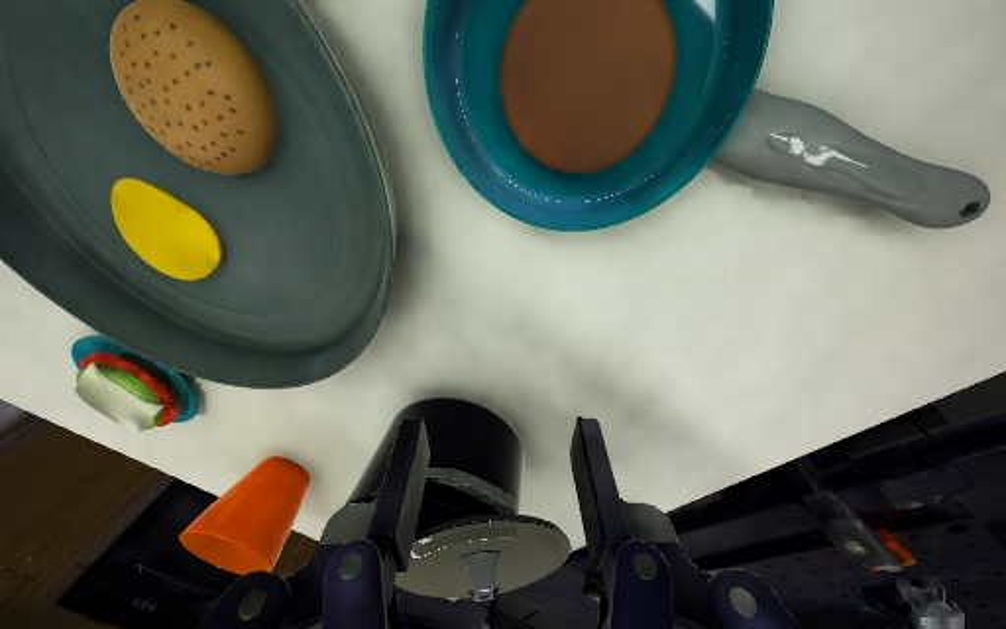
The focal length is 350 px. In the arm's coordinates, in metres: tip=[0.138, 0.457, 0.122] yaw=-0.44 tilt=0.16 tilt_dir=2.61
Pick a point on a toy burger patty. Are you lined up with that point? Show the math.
Toy burger patty: pixel (560, 69)
Where the gripper would land: (526, 294)
Gap right in the picture ≈ 0.011 m
Gap up in the picture ≈ 0.107 m
Picture right, in the arm's axes = (cos(yaw), sin(yaw)) = (cos(-0.44), sin(-0.44)) = (0.905, -0.426)
Picture up, in the arm's axes = (-sin(yaw), cos(yaw)) = (0.426, 0.905)
Move = gap right · picture right + gap up · picture up = 0.011 · (0.905, -0.426) + 0.107 · (0.426, 0.905) = (0.056, 0.092) m
Goal = tip + move = (0.138, 0.457) + (0.056, 0.092) = (0.194, 0.549) m
Distance to move = √(0.056² + 0.092²) = 0.108 m
Lined up (within 0.02 m)? 0.108 ≥ 0.02, so no
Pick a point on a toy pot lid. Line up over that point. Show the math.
Toy pot lid: pixel (507, 565)
Where the gripper would land: (526, 294)
Gap right in the picture ≈ 0.002 m
Gap up in the picture ≈ -0.136 m
Picture right, in the arm's axes = (cos(yaw), sin(yaw)) = (cos(-0.44), sin(-0.44)) = (0.905, -0.426)
Picture up, in the arm's axes = (-sin(yaw), cos(yaw)) = (0.426, 0.905)
Move = gap right · picture right + gap up · picture up = 0.002 · (0.905, -0.426) + (-0.136) · (0.426, 0.905) = (-0.056, -0.124) m
Goal = tip + move = (0.138, 0.457) + (-0.056, -0.124) = (0.082, 0.333) m
Distance to move = √((-0.056)² + (-0.124)²) = 0.136 m
Lined up before moving (within 0.02 m)? 0.136 ≥ 0.02, so no
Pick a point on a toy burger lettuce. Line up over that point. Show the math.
Toy burger lettuce: pixel (124, 398)
Where the gripper would land: (526, 294)
Gap right in the picture ≈ -0.311 m
Gap up in the picture ≈ -0.104 m
Picture right, in the arm's axes = (cos(yaw), sin(yaw)) = (cos(-0.44), sin(-0.44)) = (0.905, -0.426)
Picture up, in the arm's axes = (-sin(yaw), cos(yaw)) = (0.426, 0.905)
Move = gap right · picture right + gap up · picture up = -0.311 · (0.905, -0.426) + (-0.104) · (0.426, 0.905) = (-0.326, 0.038) m
Goal = tip + move = (0.138, 0.457) + (-0.326, 0.038) = (-0.188, 0.495) m
Distance to move = √((-0.326)² + 0.038²) = 0.328 m
Lined up before moving (within 0.02 m)? 0.328 ≥ 0.02, so no
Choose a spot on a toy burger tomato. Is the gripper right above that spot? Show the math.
Toy burger tomato: pixel (169, 407)
Where the gripper would land: (526, 294)
Gap right in the picture ≈ -0.291 m
Gap up in the picture ≈ -0.122 m
Picture right, in the arm's axes = (cos(yaw), sin(yaw)) = (cos(-0.44), sin(-0.44)) = (0.905, -0.426)
Picture up, in the arm's axes = (-sin(yaw), cos(yaw)) = (0.426, 0.905)
Move = gap right · picture right + gap up · picture up = -0.291 · (0.905, -0.426) + (-0.122) · (0.426, 0.905) = (-0.315, 0.014) m
Goal = tip + move = (0.138, 0.457) + (-0.315, 0.014) = (-0.177, 0.471) m
Distance to move = √((-0.315)² + 0.014²) = 0.315 m
Lined up (within 0.02 m)? 0.315 ≥ 0.02, so no
